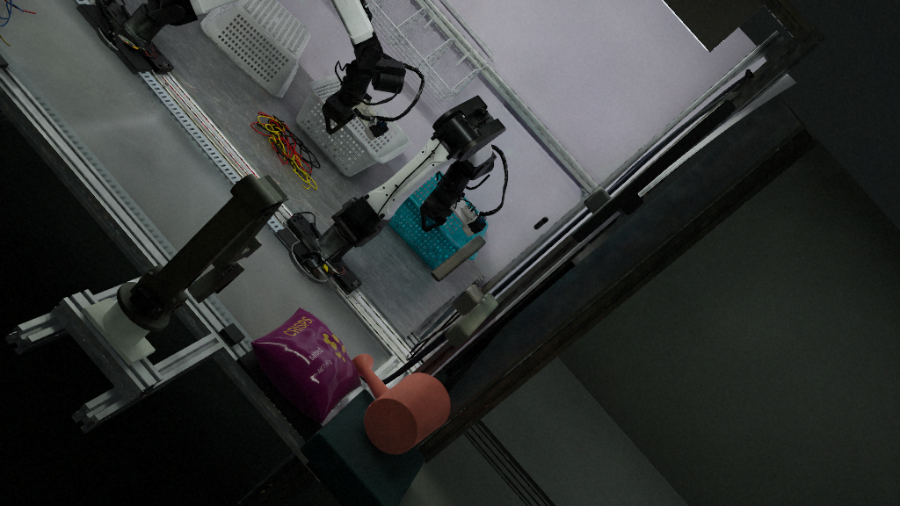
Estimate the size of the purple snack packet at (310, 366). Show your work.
True size ≈ 16.1 cm
Edge pixels: (275, 329), (341, 399)
Size in the image = √((341 - 275)² + (399 - 329)²) = 96 px
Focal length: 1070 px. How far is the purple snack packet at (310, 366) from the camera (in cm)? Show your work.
Depth = focal length × true size / size in the image = 1070 × 16.1 / 96 = 179.4 cm
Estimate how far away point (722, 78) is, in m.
2.707
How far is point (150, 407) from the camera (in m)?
2.752
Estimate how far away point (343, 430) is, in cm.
172.8
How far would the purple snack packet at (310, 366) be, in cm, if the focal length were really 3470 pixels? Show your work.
Depth = focal length × true size / size in the image = 3470 × 16.1 / 96 = 581.9 cm
